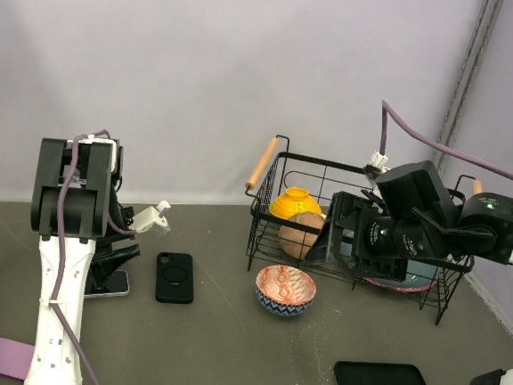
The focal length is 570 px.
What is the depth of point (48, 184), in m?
0.724
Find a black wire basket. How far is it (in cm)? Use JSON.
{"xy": [254, 176], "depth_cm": 116.5}
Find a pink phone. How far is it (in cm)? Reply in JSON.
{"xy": [15, 365], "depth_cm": 93.8}
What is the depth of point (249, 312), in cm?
111.3
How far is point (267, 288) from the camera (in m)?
1.151
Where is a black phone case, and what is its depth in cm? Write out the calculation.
Location: (175, 280)
Endpoints: (156, 278), (193, 278)
Size in the image = 193 - 156 = 37 px
Physical size ≈ 7.7 cm
Depth = focal length × physical size / size in the image = 570 × 7.7 / 37 = 118.6 cm
